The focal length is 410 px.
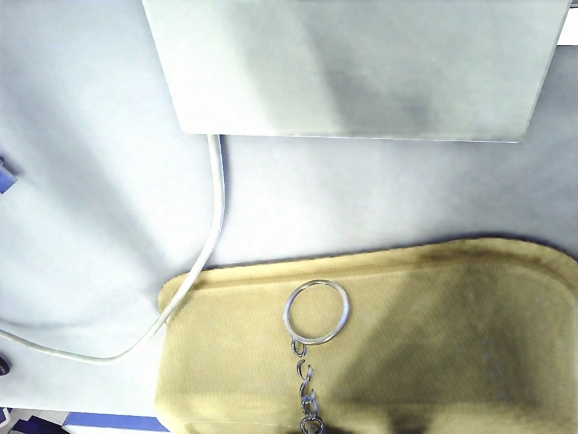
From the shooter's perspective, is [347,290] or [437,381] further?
[347,290]

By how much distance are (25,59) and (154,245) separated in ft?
0.26

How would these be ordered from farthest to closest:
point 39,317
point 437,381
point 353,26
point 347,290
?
point 39,317, point 347,290, point 437,381, point 353,26

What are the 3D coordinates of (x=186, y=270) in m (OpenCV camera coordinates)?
(-0.044, 0.023, 0.178)

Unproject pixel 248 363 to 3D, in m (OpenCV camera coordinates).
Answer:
(-0.015, 0.053, 0.150)

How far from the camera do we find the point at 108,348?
0.25 metres

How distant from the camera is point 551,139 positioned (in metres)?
0.11

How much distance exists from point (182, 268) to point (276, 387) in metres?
0.07

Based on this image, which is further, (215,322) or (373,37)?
(215,322)

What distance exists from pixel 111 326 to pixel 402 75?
0.21 metres

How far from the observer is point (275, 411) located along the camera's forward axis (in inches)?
5.47

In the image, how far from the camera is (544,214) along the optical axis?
4.90 inches

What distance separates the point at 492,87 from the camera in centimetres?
6.8

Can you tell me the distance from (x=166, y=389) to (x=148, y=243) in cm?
5.7

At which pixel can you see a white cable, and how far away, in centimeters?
(191, 276), 16.6 centimeters

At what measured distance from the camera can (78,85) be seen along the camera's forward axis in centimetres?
12.1

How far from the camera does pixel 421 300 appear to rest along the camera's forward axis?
0.447 ft

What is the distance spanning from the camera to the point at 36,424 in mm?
403
